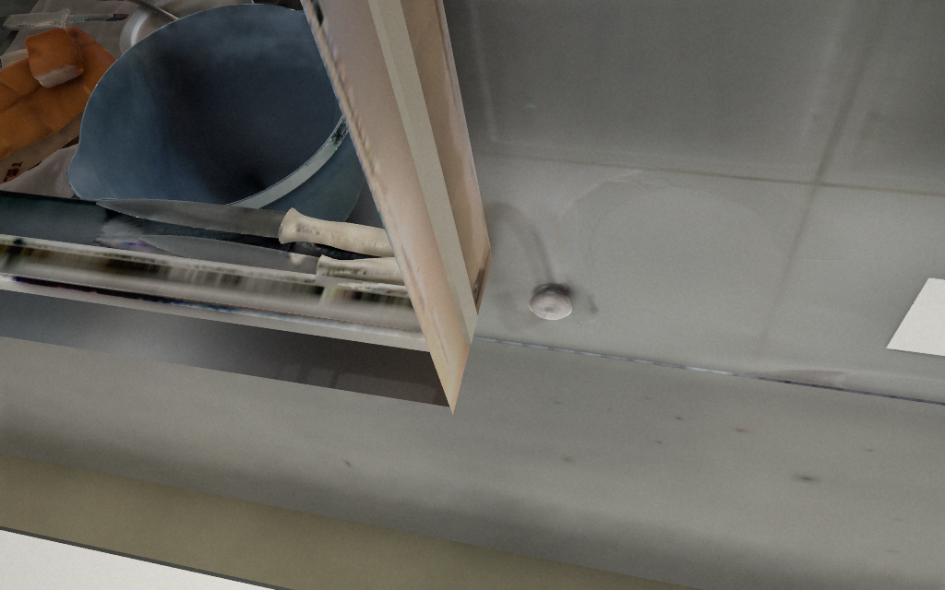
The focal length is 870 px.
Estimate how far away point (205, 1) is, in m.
1.394
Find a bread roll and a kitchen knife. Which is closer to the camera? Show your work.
Bread roll: at (53, 65), depth ≈ 118.8 cm
Kitchen knife: at (348, 238), depth ≈ 79.2 cm
Comparison: 79.2 < 118.8
Closer to the camera: kitchen knife
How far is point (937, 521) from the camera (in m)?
1.123
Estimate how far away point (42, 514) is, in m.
1.951
